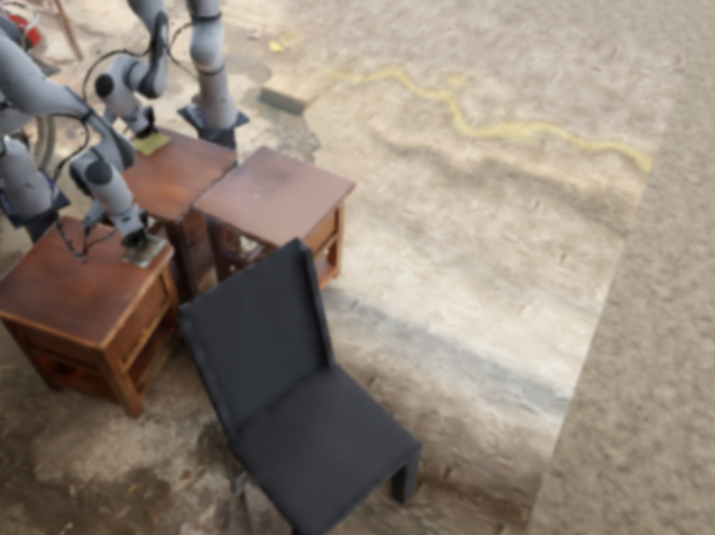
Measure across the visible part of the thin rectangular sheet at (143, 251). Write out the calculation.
True size ≈ 12.1 cm
Opposite edges: (131, 264), (157, 237)
Apparent size = √((157 - 131)² + (264 - 237)²) = 37 px
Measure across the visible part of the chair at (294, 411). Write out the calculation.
True size ≈ 62.4 cm
Opposite edges: (221, 281), (351, 512)
Apparent size = √((351 - 221)² + (512 - 281)²) = 265 px
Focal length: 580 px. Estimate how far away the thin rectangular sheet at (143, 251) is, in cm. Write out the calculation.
Depth = focal length × true size / apparent size = 580 × 12.1 / 37 = 189.7 cm
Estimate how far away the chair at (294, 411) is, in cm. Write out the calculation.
Depth = focal length × true size / apparent size = 580 × 62.4 / 265 = 136.6 cm
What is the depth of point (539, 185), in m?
2.70
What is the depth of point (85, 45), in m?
3.45
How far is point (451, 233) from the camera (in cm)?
249.9
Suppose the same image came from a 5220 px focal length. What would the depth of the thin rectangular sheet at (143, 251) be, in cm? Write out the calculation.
Depth = focal length × true size / apparent size = 5220 × 12.1 / 37 = 1707.1 cm
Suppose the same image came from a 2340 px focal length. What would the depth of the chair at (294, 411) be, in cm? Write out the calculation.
Depth = focal length × true size / apparent size = 2340 × 62.4 / 265 = 551.0 cm
